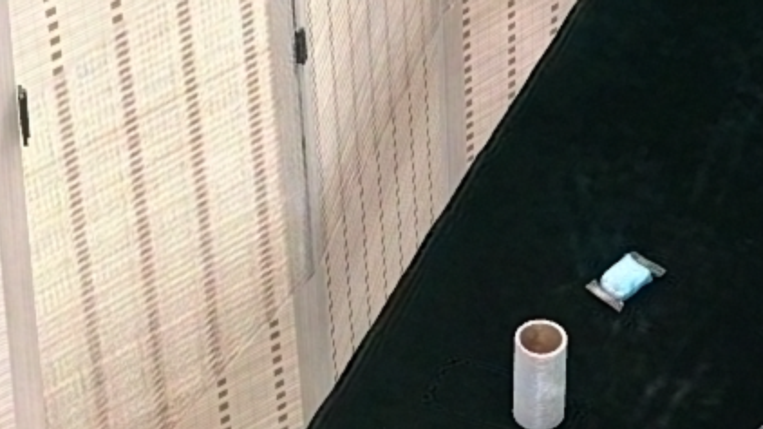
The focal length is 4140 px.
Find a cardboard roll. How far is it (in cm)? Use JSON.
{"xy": [545, 341], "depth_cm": 368.4}
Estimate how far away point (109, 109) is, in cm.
379.7
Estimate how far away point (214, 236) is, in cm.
400.1
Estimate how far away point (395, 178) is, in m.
4.44
